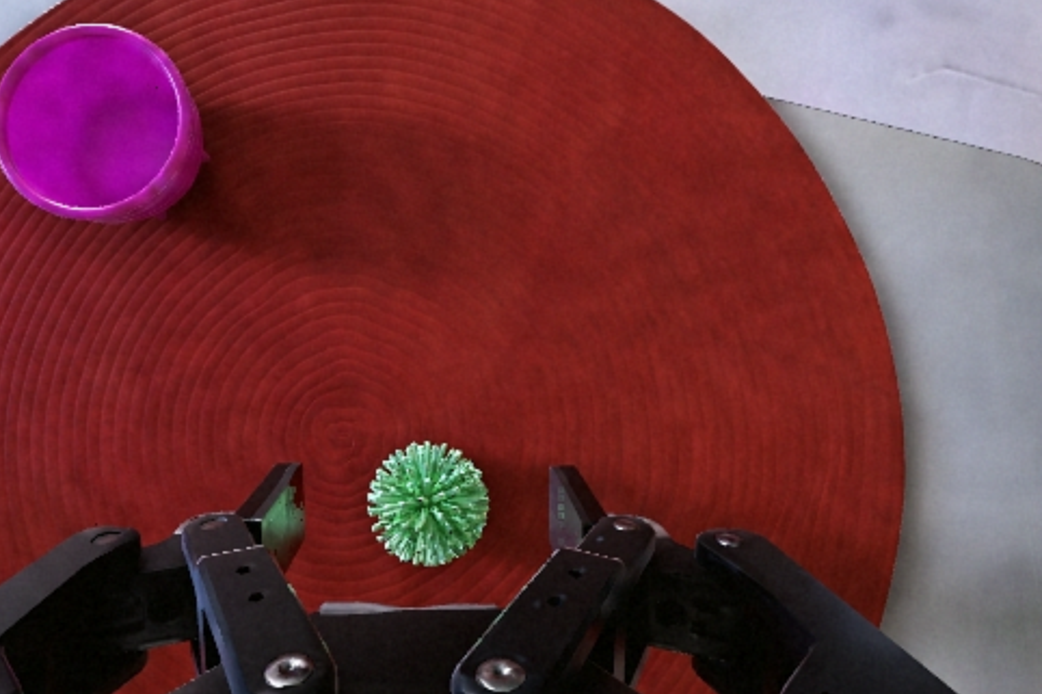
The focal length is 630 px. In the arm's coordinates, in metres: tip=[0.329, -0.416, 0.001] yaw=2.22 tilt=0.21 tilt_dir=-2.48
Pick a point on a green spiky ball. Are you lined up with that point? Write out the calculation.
Green spiky ball: pixel (450, 500)
Spot straight below the gripper: (429, 485)
Error right in the image: about 0.007 m
Error up in the image: about -0.006 m
Image right, in the arm's axes = (cos(yaw), sin(yaw)) = (cos(2.22), sin(2.22)) = (-0.605, 0.797)
Image up, in the arm's axes = (-sin(yaw), cos(yaw)) = (-0.797, -0.605)
Move = error right * image right + error up * image up = 0.007 * (-0.605, 0.797) + (-0.006) * (-0.797, -0.605) = (0.001, 0.009) m
Target = tip + move = (0.329, -0.416) + (0.001, 0.009) = (0.330, -0.407) m
Length of the move = sqrt(0.001^2 + 0.009^2) = 0.009 m
Lined up (within 0.02 m)? 0.009 < 0.02, so yes
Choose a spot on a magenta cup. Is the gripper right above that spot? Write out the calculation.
Magenta cup: pixel (61, 132)
Spot straight below the gripper: (429, 485)
Error right in the image: about -0.123 m
Error up in the image: about 0.113 m
Image right, in the arm's axes = (cos(yaw), sin(yaw)) = (cos(2.22), sin(2.22)) = (-0.605, 0.797)
Image up, in the arm's axes = (-sin(yaw), cos(yaw)) = (-0.797, -0.605)
Move = error right * image right + error up * image up = -0.123 * (-0.605, 0.797) + 0.113 * (-0.797, -0.605) = (-0.016, -0.166) m
Target = tip + move = (0.329, -0.416) + (-0.016, -0.166) = (0.313, -0.582) m
Length of the move = sqrt((-0.016)^2 + (-0.166)^2) = 0.167 m
Lined up (within 0.02 m)? 0.167 >= 0.02, so no
